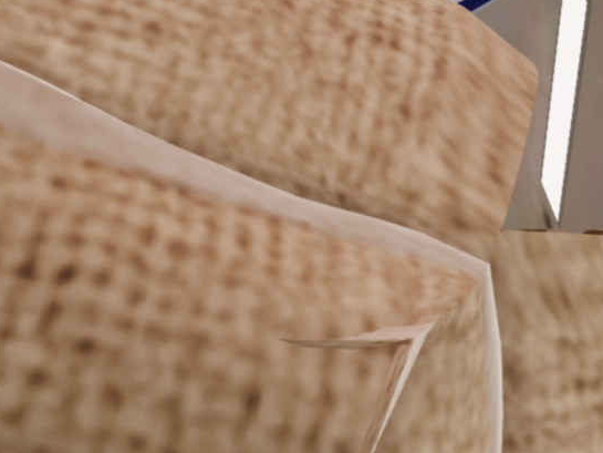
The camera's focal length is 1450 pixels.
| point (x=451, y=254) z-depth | 10.4 cm |
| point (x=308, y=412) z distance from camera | 8.9 cm |
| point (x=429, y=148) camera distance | 13.0 cm |
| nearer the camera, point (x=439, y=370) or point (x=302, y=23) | point (x=439, y=370) |
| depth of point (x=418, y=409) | 9.5 cm |
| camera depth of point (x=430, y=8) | 14.3 cm |
